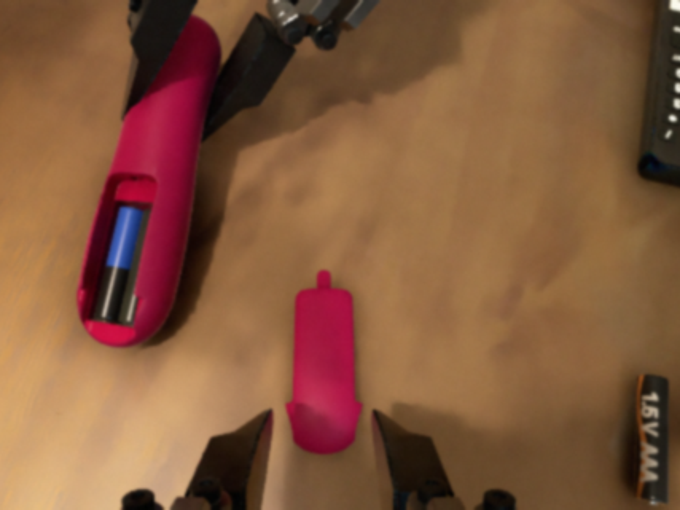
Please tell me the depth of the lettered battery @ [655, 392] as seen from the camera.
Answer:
Maybe 203 mm.
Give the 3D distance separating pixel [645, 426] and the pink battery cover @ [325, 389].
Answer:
Estimated: 115 mm.
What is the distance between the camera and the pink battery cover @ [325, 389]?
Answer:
Its depth is about 203 mm.
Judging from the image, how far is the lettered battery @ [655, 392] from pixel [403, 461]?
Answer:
About 120 mm.
